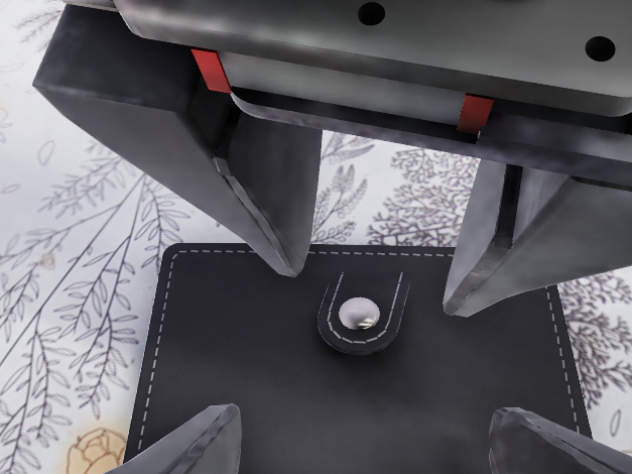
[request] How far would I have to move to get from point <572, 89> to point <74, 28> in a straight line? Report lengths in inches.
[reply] 2.4 in
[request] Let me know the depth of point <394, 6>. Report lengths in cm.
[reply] 5.6 cm
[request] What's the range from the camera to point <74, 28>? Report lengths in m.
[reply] 0.081 m
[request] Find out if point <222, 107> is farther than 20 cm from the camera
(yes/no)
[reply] no
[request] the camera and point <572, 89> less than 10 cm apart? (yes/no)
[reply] yes
